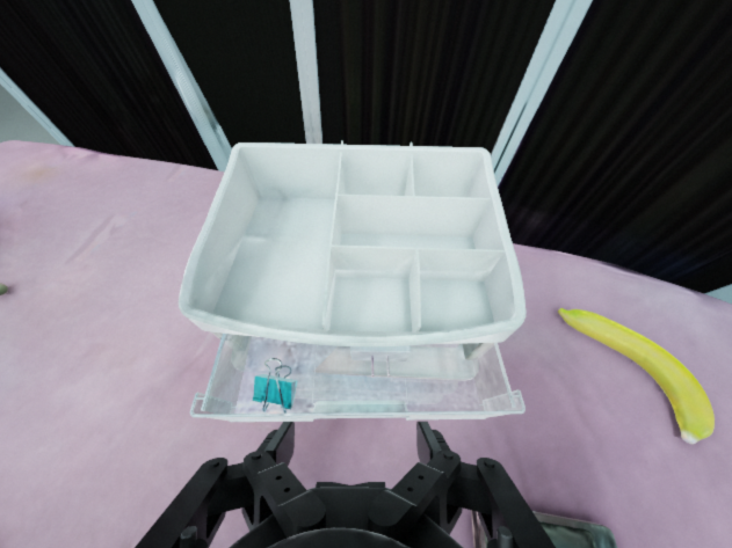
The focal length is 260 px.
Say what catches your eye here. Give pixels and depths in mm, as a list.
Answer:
- teal binder clip (270, 392): 204 mm
- yellow banana (647, 353): 339 mm

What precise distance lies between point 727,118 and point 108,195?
42.20 inches

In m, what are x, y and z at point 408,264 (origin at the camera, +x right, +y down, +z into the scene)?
(0.030, -0.007, 0.190)

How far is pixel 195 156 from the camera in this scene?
100.8 centimetres

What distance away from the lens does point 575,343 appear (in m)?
0.37

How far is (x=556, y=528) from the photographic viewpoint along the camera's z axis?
0.809 feet

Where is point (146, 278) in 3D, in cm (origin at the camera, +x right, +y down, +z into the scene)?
(-35.7, 0.7, 42.8)

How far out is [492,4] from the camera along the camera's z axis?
0.45 metres

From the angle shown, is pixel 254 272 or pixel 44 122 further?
pixel 44 122

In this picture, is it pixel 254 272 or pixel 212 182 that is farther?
pixel 212 182

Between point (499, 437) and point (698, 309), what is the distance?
0.39 m

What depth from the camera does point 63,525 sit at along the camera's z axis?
26.4 centimetres

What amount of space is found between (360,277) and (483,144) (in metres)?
0.58

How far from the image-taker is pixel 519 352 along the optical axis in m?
0.36

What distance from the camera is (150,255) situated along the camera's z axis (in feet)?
1.49

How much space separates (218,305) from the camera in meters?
0.19

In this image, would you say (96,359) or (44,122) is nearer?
(96,359)

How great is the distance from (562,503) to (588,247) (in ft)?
1.89
